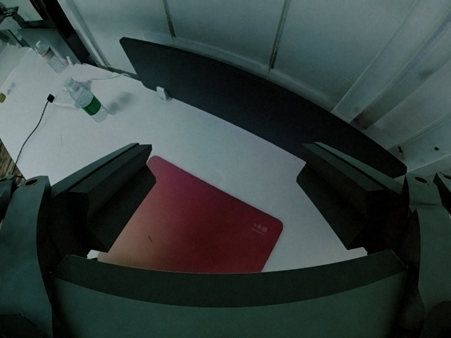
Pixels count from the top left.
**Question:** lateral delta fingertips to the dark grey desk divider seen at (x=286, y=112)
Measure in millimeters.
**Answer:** It's 136 millimeters to the right.

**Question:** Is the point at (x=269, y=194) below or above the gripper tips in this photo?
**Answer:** In the photo, the point at (x=269, y=194) is below the gripper tips.

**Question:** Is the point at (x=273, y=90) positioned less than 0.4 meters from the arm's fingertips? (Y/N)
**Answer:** Y.

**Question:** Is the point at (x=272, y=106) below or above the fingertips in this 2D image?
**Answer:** The point at (x=272, y=106) appears above the fingertips in the 2D image.

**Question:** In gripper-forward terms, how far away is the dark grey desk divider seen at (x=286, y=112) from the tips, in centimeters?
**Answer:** The dark grey desk divider seen at (x=286, y=112) is 32.7 centimeters ahead.

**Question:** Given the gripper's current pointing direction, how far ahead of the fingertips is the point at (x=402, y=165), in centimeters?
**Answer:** I'd say 19.8 centimeters.

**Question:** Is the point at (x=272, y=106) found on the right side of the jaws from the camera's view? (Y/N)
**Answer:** Y.

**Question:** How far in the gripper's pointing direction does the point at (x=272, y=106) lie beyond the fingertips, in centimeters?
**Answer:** Approx. 33.9 centimeters.

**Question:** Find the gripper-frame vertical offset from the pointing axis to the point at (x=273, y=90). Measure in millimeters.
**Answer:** The up/down offset of the point at (x=273, y=90) from the tool axis, in the gripper's frame, is 52 millimeters up.

